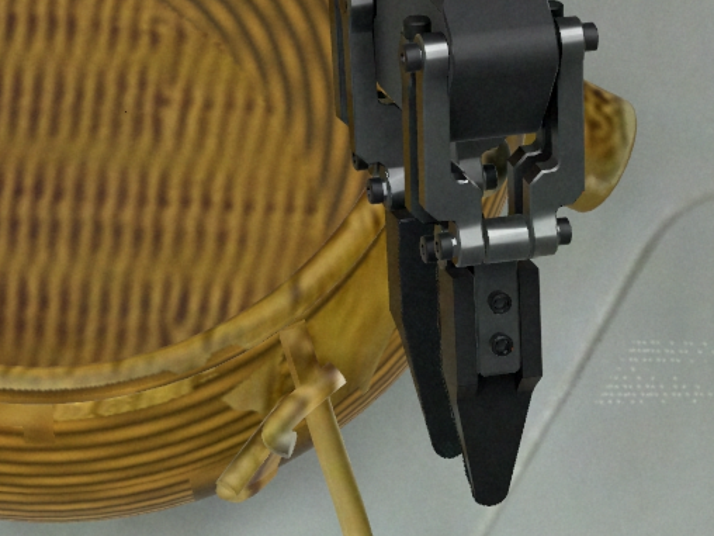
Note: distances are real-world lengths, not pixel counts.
Q1. How much is the distance from pixel (x=478, y=398) to pixel (x=26, y=138)? Round it.
A1. Estimated: 0.3 meters.

Q2. how far away is pixel (x=354, y=308) from the camera in this shot
Round it.
A2. Roughly 1.4 meters from the viewpoint.

Q3. For pixel (x=478, y=398) and pixel (x=26, y=138), which is farther from the camera?
A3. It's pixel (x=26, y=138).

Q4. Compare the depth of pixel (x=419, y=78) and pixel (x=58, y=294). Which is farther?
A4. Pixel (x=58, y=294), it's more distant.

Q5. Could you check if pixel (x=92, y=16) is closer to the camera than 2 meters?
A5. yes

Q6. Now find how far pixel (x=354, y=308) is from pixel (x=419, y=78). Round it.
A6. That's roughly 0.2 meters.

